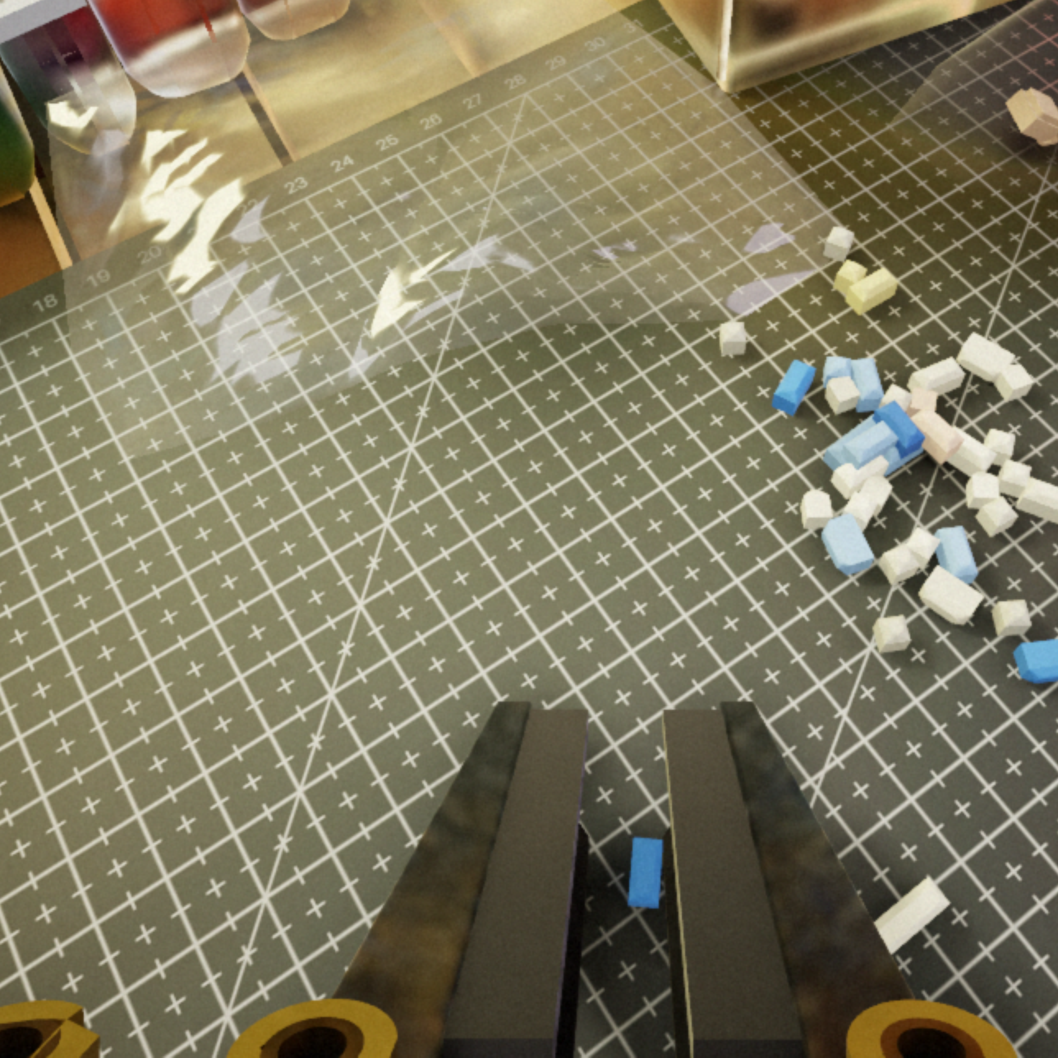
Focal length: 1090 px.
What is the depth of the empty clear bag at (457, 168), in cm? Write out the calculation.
Actual size ≈ 12.6 cm
Edges: (61, 259), (734, 105)
Apparent size = √((734 − 61)² + (259 − 105)²) = 690 px
Depth = focal length × actual size ÷ apparent size = 1090 × 12.6 ÷ 690 = 19.9 cm
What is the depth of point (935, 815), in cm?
15.2
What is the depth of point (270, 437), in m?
0.18
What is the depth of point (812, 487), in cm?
17.8
